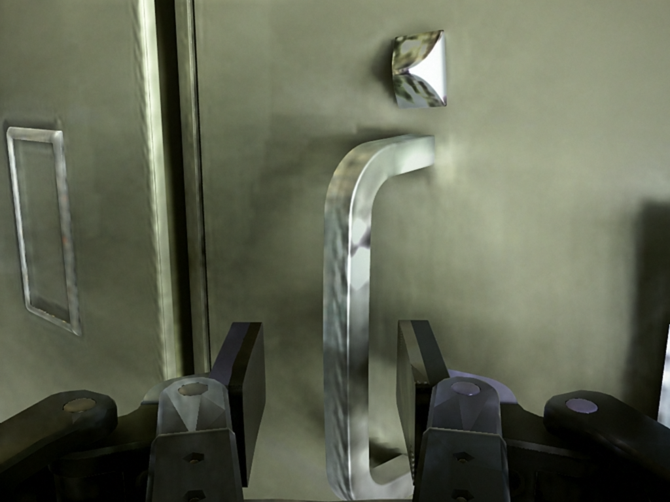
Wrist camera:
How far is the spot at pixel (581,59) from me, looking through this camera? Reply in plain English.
Close to 0.138 m.

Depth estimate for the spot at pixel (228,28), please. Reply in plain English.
I'd estimate 0.210 m.

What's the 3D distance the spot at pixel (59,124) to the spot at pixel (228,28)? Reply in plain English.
I get 0.104 m.

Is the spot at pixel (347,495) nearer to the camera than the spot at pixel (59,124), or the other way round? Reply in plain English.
That would be the spot at pixel (347,495).

